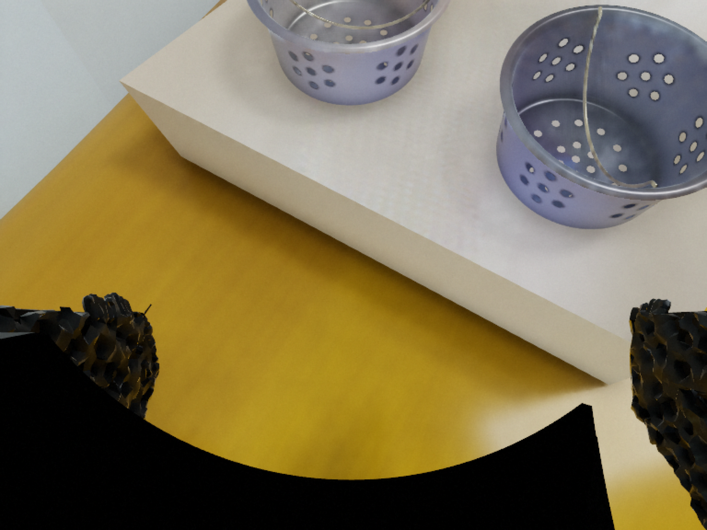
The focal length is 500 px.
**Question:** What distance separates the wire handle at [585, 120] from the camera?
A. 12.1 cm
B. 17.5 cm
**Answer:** B.

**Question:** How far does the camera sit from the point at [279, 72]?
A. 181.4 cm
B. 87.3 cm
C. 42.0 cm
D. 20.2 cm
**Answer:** D.

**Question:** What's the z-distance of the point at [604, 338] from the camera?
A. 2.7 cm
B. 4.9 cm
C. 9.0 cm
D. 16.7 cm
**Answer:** D.

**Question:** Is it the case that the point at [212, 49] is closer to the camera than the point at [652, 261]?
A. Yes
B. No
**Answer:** B.

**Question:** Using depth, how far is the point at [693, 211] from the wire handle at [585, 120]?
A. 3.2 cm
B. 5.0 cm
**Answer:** B.

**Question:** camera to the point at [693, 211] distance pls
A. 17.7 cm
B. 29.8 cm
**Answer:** A.

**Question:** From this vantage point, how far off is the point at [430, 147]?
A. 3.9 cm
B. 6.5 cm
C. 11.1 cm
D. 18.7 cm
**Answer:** D.

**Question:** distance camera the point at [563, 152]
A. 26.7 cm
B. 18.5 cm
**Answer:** B.

